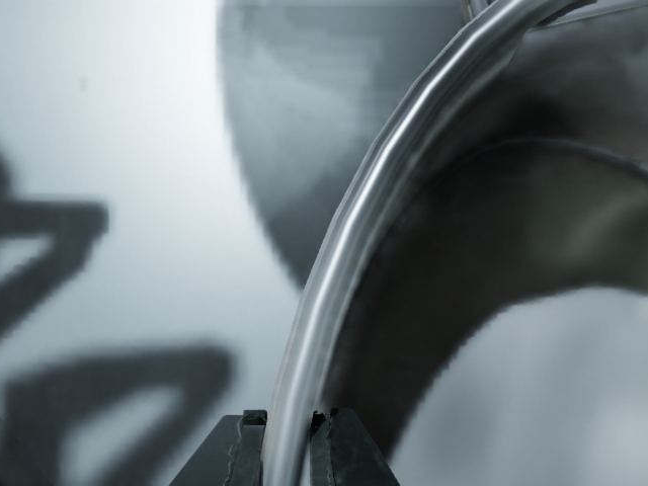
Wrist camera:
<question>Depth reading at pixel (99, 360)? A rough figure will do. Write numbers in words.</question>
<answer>Twenty-three centimetres.</answer>
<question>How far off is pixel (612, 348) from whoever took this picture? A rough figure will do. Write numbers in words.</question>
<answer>Fourteen centimetres.</answer>
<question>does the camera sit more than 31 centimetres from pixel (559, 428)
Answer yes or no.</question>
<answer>No.</answer>
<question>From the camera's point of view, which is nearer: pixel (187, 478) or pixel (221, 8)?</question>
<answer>Pixel (187, 478).</answer>
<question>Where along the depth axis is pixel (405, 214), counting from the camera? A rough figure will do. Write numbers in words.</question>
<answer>Fifteen centimetres.</answer>
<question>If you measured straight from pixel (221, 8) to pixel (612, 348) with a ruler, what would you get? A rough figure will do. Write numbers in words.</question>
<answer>Sixteen centimetres.</answer>
